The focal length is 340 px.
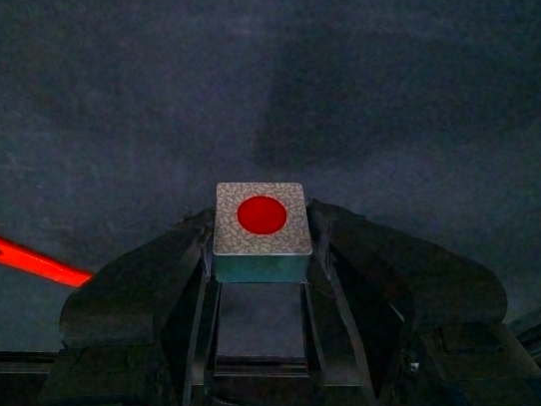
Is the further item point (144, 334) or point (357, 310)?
point (357, 310)

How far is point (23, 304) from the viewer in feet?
0.97

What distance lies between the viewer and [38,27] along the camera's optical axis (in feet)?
0.40

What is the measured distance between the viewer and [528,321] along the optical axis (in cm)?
36.6

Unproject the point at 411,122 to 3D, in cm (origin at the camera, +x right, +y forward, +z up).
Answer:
(6.5, 16.3, 3.7)

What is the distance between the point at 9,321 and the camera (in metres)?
0.32

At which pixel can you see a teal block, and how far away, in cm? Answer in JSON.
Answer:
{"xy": [247, 239], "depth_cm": 12.8}

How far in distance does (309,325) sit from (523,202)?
0.477 feet

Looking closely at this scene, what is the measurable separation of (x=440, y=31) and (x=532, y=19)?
3.2cm

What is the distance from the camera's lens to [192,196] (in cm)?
19.5

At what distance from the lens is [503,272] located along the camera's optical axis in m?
0.28

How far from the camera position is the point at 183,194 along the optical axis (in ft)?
0.63

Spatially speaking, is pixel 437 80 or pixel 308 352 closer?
pixel 437 80

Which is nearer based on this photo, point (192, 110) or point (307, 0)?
point (307, 0)

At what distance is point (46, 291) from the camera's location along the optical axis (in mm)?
277

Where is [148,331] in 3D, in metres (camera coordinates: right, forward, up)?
(-0.025, 0.070, -0.027)

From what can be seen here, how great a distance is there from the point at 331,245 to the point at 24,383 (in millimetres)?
456

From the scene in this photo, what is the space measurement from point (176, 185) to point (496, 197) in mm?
184

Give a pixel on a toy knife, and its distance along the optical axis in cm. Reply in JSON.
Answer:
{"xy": [31, 259], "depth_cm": 22.9}
